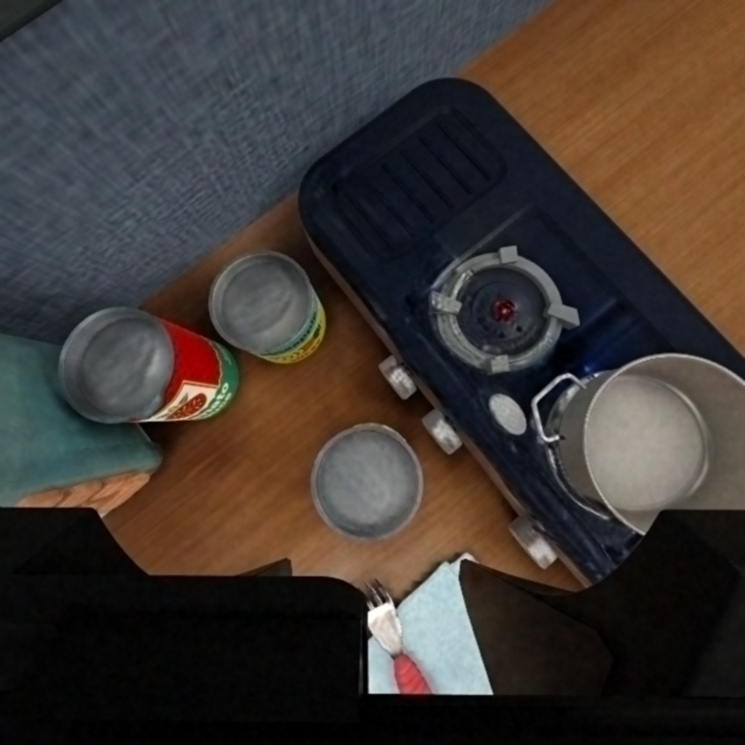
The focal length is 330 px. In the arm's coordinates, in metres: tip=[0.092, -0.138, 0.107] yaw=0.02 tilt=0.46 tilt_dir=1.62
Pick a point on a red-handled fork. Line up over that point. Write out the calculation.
Red-handled fork: pixel (389, 619)
Going straight down, the gripper lands at: (376, 528)
Gap right in the image: about 0.008 m
Gap up in the image: about -0.072 m
Image right, in the arm's axes = (cos(yaw), sin(yaw)) = (cos(0.02), sin(0.02)) = (1.000, 0.020)
Image up, in the arm's axes = (-sin(yaw), cos(yaw)) = (-0.020, 1.000)
Move = gap right * image right + gap up * image up = 0.008 * (1.000, 0.020) + (-0.072) * (-0.020, 1.000) = (0.009, -0.072) m
Target = tip + move = (0.092, -0.138) + (0.009, -0.072) = (0.101, -0.210) m
Length of the move = sqrt(0.009^2 + (-0.072)^2) = 0.073 m
Lined up before the move (within 0.02 m)? 0.073 >= 0.02, so no
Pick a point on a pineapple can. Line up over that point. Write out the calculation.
Pineapple can: pixel (306, 346)
Going straight down, the gripper lands at: (376, 528)
Gap right in the image: about -0.049 m
Gap up in the image: about 0.112 m
Image right, in the arm's axes = (cos(yaw), sin(yaw)) = (cos(0.02), sin(0.02)) = (1.000, 0.020)
Image up, in the arm's axes = (-sin(yaw), cos(yaw)) = (-0.020, 1.000)
Move = gap right * image right + gap up * image up = -0.049 * (1.000, 0.020) + 0.112 * (-0.020, 1.000) = (-0.051, 0.111) m
Target = tip + move = (0.092, -0.138) + (-0.051, 0.111) = (0.041, -0.027) m
Length of the move = sqrt((-0.051)^2 + 0.111^2) = 0.122 m
Lined up before the move (within 0.02 m)? 0.122 >= 0.02, so no
